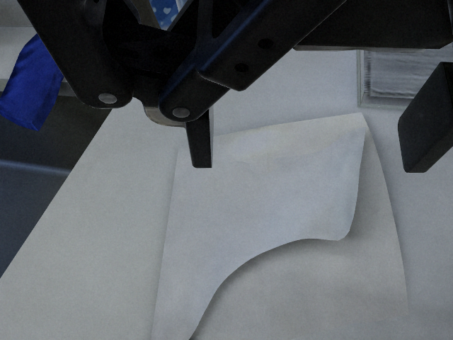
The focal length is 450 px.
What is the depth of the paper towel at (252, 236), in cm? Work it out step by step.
Physical span ≈ 14.6 cm
Edges: (163, 249), (393, 216)
Span in pixels = √((393 − 163)² + (249 − 216)²) = 232 px
Distance = focal length × physical span / span in pixels = 450 × 14.6 / 232 = 28.3 cm
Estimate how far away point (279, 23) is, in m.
0.083
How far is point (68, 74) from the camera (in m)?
0.106
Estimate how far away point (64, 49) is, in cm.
9.7
